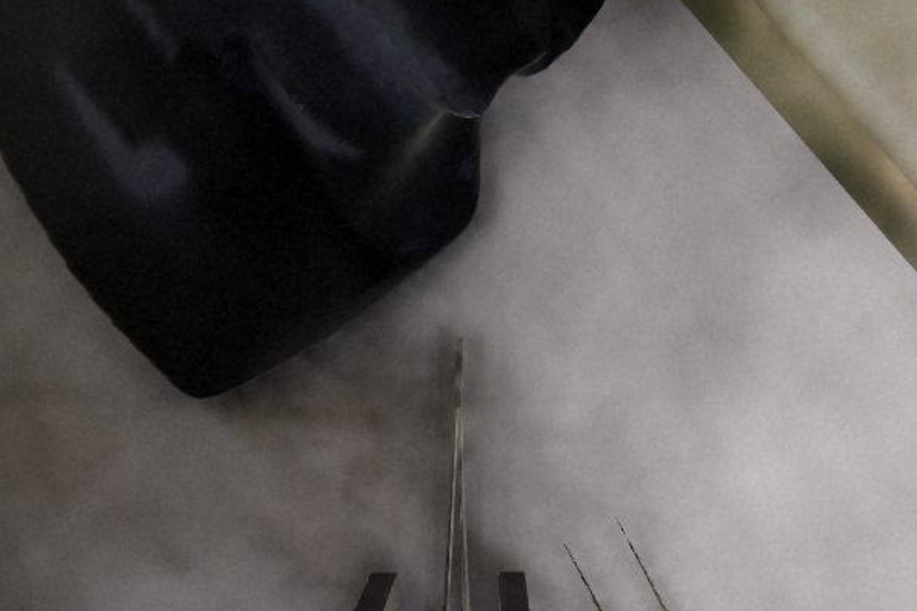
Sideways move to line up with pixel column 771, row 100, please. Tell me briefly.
Around 0.08 meters right.
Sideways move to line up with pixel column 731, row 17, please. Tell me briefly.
Around 0.07 meters right.
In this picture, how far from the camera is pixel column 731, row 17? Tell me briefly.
Close to 0.15 meters.
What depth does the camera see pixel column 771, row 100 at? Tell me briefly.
Close to 0.15 meters.
